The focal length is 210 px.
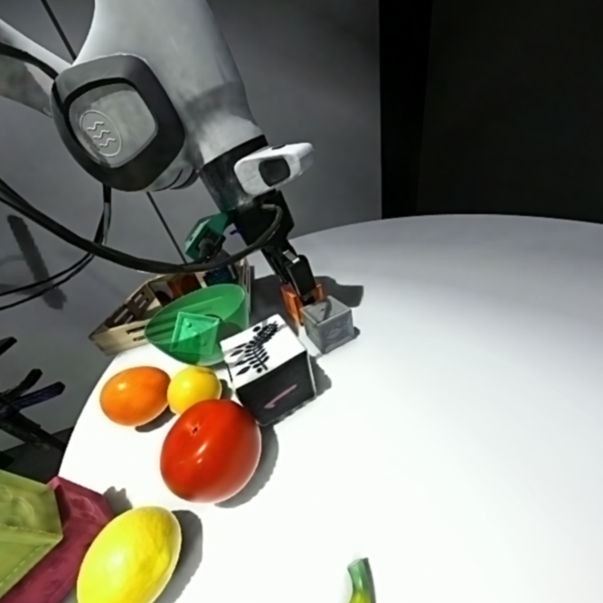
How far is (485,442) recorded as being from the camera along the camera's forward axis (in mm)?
173

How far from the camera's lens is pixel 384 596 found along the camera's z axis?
11.7cm

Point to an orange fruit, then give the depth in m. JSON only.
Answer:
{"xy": [128, 394], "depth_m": 0.224}

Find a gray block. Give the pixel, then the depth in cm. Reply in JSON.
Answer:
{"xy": [333, 322], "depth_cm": 28.4}

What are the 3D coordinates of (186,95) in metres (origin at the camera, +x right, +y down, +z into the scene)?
(-0.101, -0.178, 0.196)

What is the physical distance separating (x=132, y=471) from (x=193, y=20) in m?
0.41

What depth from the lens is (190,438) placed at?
0.15m

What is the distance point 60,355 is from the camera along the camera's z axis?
1.01m

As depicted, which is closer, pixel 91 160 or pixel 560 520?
pixel 560 520

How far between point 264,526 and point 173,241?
1024mm

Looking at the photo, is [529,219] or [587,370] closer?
[587,370]

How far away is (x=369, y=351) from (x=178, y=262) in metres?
0.97

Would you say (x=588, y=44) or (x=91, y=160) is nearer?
(x=91, y=160)

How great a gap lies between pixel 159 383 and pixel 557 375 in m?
0.43

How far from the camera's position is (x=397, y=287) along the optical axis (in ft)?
1.33

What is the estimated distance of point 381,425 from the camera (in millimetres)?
201

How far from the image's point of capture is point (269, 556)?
0.457 feet

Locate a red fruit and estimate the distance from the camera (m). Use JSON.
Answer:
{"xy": [192, 452], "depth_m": 0.142}

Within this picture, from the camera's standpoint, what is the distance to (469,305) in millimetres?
322

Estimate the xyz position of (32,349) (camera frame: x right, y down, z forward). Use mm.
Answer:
(-1272, 237, 961)
